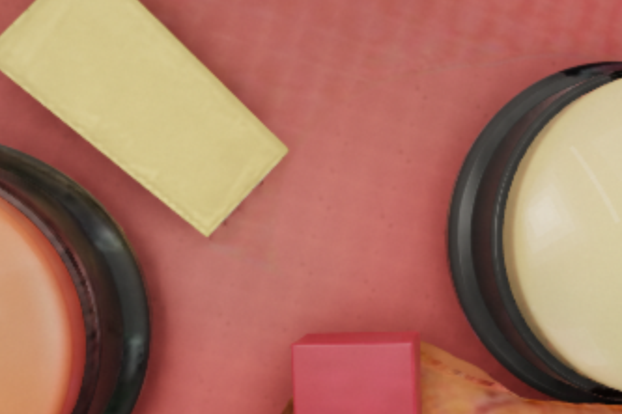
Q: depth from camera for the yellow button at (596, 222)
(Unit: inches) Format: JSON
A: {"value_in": 5.2}
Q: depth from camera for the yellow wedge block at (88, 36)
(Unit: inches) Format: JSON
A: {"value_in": 5.4}
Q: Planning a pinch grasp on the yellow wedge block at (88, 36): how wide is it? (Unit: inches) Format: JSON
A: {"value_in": 1.1}
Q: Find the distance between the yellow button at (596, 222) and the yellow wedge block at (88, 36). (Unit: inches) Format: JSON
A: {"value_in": 4.4}
